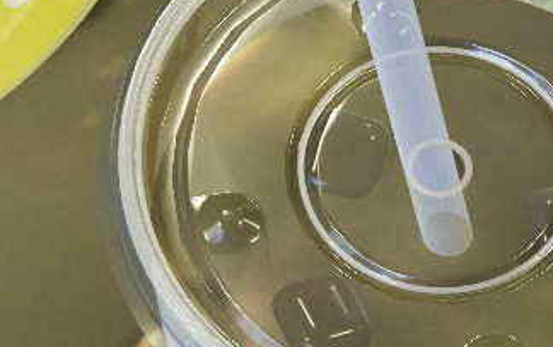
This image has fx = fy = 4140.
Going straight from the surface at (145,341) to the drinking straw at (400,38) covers 19.4 centimetres.
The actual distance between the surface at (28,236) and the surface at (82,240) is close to 1.0 centimetres.
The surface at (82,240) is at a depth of 74.0 centimetres.
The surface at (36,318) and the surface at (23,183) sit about 2.8 centimetres from each other.
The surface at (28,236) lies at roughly 74.0 centimetres from the camera.
